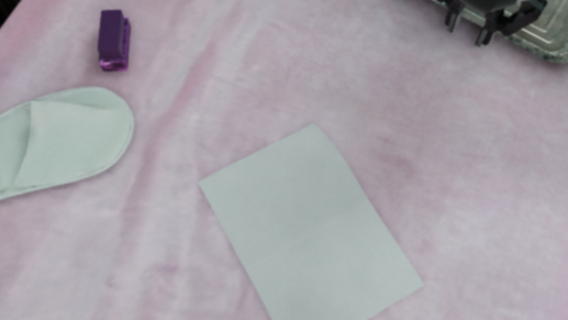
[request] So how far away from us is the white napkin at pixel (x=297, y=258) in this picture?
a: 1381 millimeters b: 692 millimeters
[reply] b: 692 millimeters
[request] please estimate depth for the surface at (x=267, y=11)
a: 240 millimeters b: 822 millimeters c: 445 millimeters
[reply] b: 822 millimeters
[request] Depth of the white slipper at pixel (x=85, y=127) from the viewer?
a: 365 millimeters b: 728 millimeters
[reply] b: 728 millimeters
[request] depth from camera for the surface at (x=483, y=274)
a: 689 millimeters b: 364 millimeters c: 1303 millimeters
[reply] a: 689 millimeters
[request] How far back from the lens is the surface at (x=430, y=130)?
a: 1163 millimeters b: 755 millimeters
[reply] b: 755 millimeters
